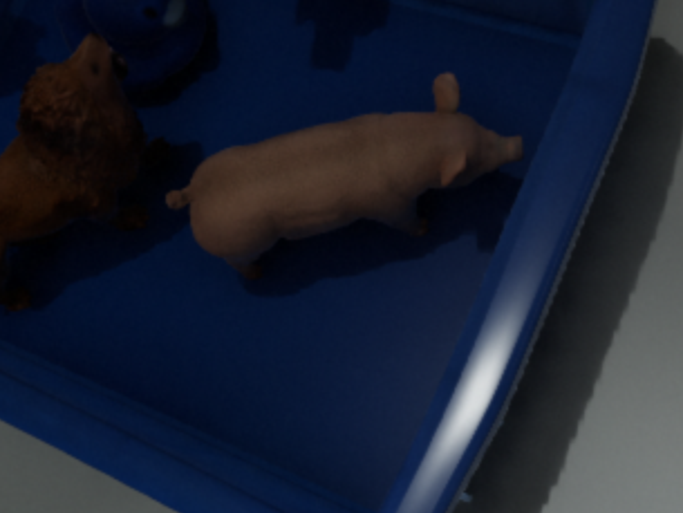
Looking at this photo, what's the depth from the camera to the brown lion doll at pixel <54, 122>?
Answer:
Around 0.285 metres.
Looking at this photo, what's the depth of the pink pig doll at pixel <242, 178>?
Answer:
Around 0.286 metres.
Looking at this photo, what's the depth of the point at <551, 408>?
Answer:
Around 0.295 metres.
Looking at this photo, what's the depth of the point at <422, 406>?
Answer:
Around 0.303 metres.
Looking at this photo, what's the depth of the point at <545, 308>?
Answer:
Around 0.234 metres.
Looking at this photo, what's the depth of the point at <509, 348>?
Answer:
Around 0.231 metres.
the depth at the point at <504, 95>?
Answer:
Around 0.323 metres.
